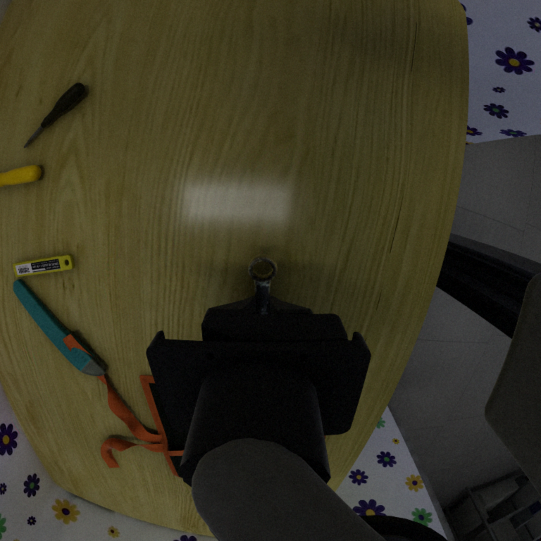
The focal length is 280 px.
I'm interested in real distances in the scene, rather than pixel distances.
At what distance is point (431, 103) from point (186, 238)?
0.829 ft

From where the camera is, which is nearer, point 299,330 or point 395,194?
point 299,330

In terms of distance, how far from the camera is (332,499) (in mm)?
52

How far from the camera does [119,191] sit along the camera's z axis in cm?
21.5

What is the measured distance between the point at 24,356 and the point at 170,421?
324 mm

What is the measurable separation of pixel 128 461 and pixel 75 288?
0.950ft

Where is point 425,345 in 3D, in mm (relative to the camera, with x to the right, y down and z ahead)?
(711, 343, 1107)

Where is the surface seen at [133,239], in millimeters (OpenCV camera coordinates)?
(-122, -28, 227)

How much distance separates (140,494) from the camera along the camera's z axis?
1.168 feet

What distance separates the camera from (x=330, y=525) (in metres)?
0.042

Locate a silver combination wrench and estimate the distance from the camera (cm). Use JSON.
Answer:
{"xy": [260, 303], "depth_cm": 21.4}

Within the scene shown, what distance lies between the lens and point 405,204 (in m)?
0.219

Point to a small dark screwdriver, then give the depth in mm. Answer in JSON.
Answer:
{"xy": [78, 87], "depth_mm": 171}

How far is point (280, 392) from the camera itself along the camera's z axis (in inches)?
3.85

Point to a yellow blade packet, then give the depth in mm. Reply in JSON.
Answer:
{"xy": [48, 263], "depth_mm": 226}

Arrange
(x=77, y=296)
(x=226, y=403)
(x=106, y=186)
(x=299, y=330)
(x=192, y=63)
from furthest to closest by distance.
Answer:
1. (x=77, y=296)
2. (x=106, y=186)
3. (x=192, y=63)
4. (x=299, y=330)
5. (x=226, y=403)

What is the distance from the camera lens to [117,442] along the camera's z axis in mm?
289

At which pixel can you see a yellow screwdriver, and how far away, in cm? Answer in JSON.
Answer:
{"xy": [9, 179], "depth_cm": 19.0}

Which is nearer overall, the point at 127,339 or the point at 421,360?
the point at 127,339

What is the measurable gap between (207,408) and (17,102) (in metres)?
0.368

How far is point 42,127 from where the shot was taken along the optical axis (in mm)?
186
